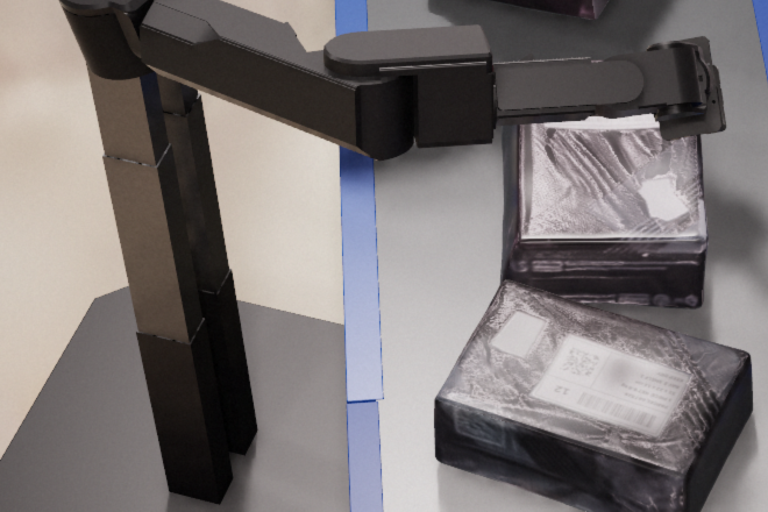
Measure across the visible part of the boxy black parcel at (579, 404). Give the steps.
True size ≈ 31.8 cm
Edges: (454, 367), (731, 451)
Size in pixels = √((731 - 454)² + (451 - 367)²) = 289 px
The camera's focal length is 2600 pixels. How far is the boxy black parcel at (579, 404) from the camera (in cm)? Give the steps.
Depth = focal length · true size / size in pixels = 2600 · 31.8 / 289 = 286.1 cm
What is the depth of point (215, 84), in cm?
270.6
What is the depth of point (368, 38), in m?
2.614
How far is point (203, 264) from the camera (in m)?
3.496
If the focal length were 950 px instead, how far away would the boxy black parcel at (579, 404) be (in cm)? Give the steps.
Depth = focal length · true size / size in pixels = 950 · 31.8 / 289 = 104.5 cm
